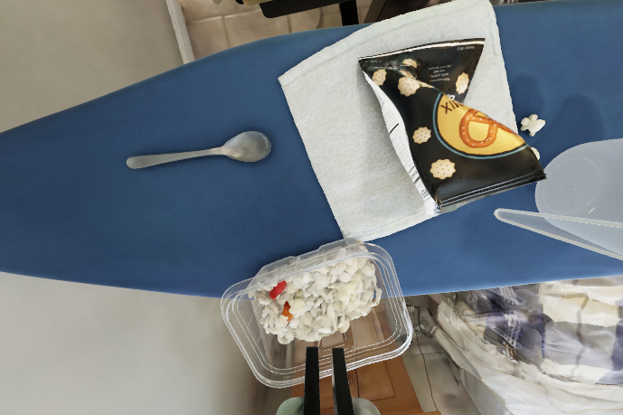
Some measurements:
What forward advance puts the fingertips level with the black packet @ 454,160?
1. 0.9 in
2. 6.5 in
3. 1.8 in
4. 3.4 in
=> 3
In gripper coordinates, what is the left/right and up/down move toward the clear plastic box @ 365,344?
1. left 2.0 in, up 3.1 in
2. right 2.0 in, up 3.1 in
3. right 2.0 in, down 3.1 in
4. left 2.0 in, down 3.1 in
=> 3
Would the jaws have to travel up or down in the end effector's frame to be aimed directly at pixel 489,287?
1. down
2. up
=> 1
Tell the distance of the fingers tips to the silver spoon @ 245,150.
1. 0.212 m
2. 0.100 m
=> 1
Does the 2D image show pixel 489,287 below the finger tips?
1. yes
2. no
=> 2
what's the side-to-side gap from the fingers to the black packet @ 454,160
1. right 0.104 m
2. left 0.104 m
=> 1
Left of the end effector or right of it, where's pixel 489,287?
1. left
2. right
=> 2
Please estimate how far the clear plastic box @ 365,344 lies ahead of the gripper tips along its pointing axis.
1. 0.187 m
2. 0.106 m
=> 2
